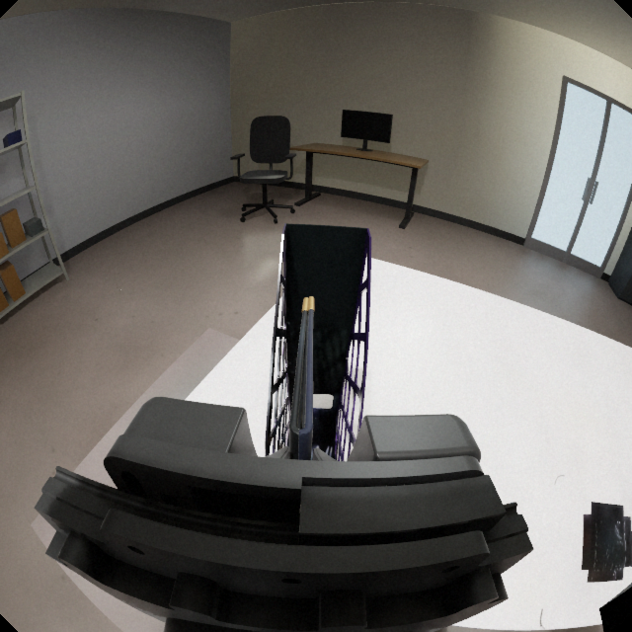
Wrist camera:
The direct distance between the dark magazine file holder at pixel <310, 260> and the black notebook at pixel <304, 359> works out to 11.6 cm.
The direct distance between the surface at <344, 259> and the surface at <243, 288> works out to 185.6 cm.
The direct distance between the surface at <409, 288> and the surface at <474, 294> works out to 19.1 cm.
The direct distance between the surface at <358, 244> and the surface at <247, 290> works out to 184.2 cm.
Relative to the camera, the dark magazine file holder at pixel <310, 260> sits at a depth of 27.3 cm.
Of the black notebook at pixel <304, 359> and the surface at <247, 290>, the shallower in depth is the black notebook at pixel <304, 359>.
